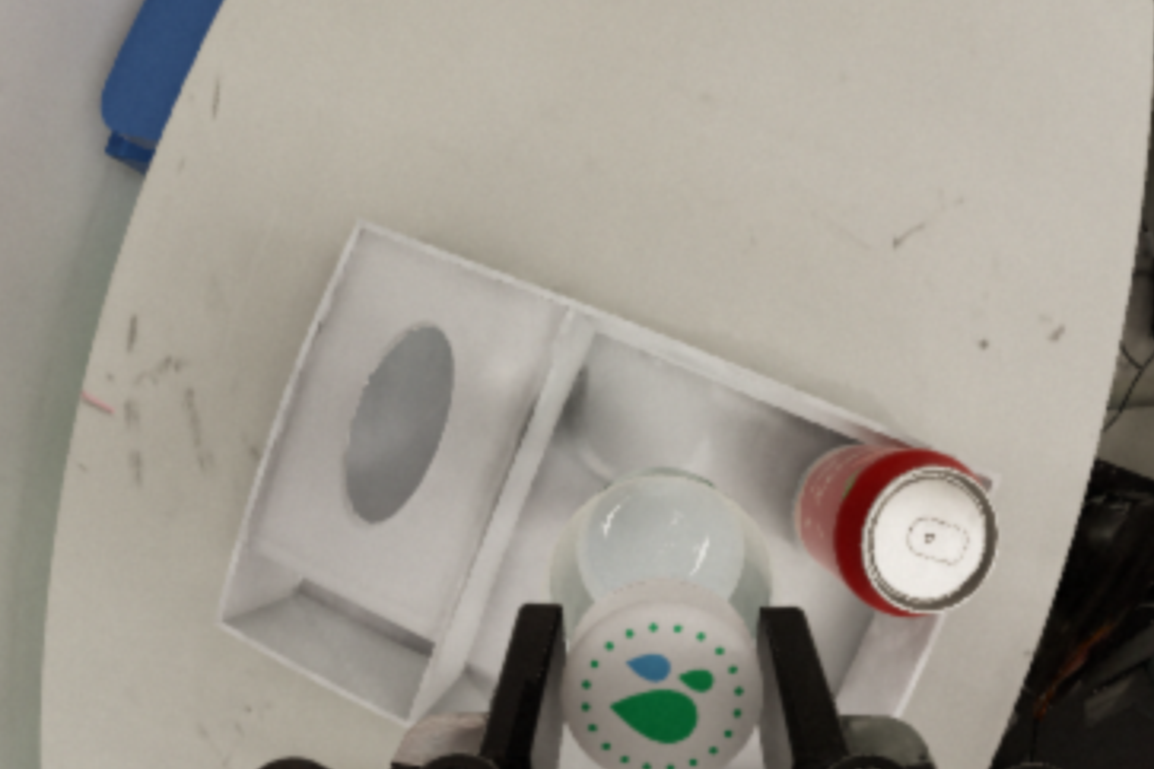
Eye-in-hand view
what depth is the red drink can located at x=929, y=529 at
A) 5.8 inches B) 17.5 inches C) 10.1 inches D) 30.3 inches
C) 10.1 inches
What would you say the width of the red drink can located at x=929, y=529 is?
A) 4.8 inches B) 2.5 inches
B) 2.5 inches
